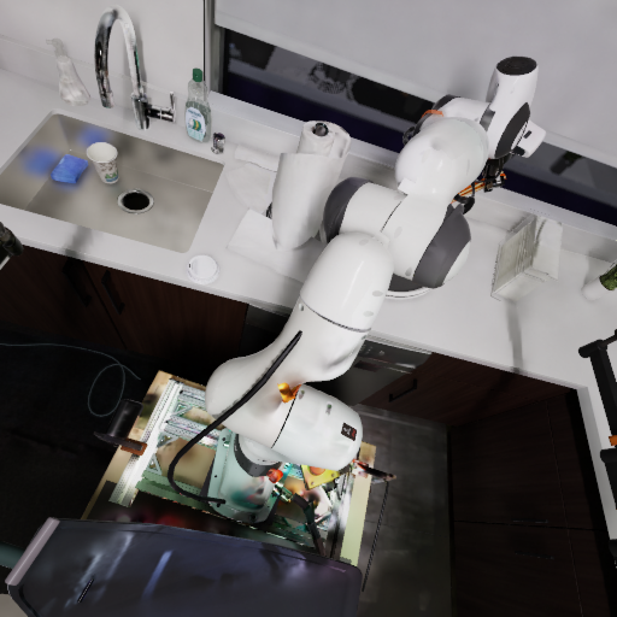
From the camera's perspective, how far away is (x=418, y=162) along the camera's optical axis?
48.7 centimetres

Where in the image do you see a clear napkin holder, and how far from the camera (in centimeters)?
[524,276], 111.8 centimeters

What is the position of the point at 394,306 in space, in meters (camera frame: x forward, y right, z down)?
(1.118, 0.264, -0.006)

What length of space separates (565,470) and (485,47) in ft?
4.324

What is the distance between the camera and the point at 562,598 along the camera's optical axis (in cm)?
111.2

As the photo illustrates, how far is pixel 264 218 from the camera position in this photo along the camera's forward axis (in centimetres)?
110.9

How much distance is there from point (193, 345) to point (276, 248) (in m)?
0.588

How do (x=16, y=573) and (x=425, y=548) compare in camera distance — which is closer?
(x=16, y=573)

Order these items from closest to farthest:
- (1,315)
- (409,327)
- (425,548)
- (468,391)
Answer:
(409,327), (468,391), (1,315), (425,548)

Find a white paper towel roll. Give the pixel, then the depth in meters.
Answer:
[306,180], 0.959 meters

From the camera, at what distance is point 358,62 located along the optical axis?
1073 mm

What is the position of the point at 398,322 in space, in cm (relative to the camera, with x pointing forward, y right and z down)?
(109.4, 26.9, 4.2)

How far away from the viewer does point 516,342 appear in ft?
3.832

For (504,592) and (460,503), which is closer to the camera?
(504,592)

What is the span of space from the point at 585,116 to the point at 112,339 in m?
1.842

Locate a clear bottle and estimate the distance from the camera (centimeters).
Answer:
(76, 90), 115.6 centimeters

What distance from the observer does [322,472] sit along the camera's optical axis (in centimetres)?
81.9

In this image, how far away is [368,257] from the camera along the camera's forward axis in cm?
44.1

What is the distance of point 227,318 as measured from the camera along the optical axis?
1.189 metres

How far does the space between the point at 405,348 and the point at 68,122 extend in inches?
51.94

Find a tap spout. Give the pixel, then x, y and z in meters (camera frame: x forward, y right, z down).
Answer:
(127, 27), at (0.939, -0.467, -0.724)
